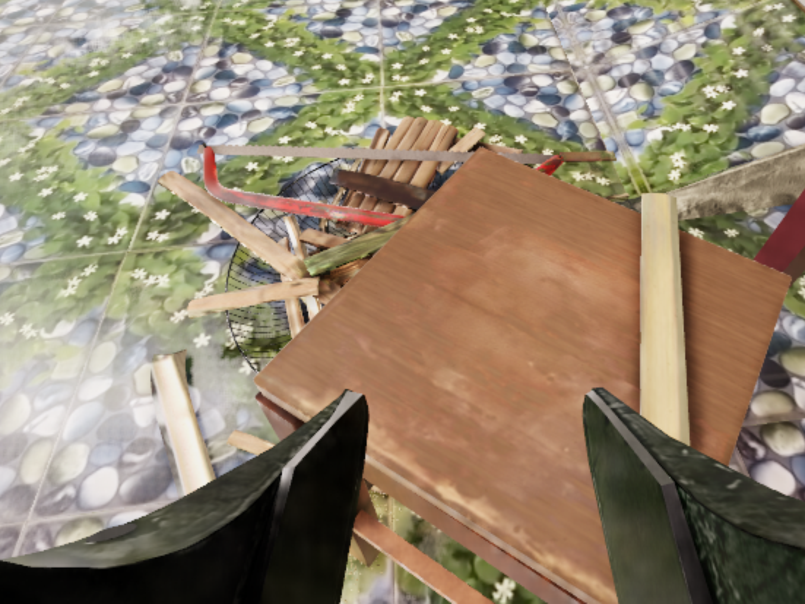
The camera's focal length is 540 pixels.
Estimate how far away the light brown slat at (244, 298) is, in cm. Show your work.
Real size ≈ 16.9 cm
Edges: (188, 309), (318, 284)
Size in pixels = sqrt((318 - 188)^2 + (309 - 284)^2) = 132 px
Depth = focal length * real size / size in pixels = 540 * 16.9 / 132 = 69.1 cm
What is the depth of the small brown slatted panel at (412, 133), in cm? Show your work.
Real size ≈ 17.9 cm
Edges: (375, 132), (483, 136)
Size in pixels = sqrt((483 - 375)^2 + (136 - 132)^2) = 108 px
Depth = focal length * real size / size in pixels = 540 * 17.9 / 108 = 89.5 cm
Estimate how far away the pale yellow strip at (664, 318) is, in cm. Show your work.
Real size ≈ 2.3 cm
Edges: (641, 320), (683, 318)
Size in pixels = sqrt((683 - 641)^2 + (320 - 318)^2) = 42 px
Depth = focal length * real size / size in pixels = 540 * 2.3 / 42 = 29.6 cm
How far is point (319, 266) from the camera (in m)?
0.71
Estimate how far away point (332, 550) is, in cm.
11.3
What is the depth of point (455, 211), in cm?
34.9
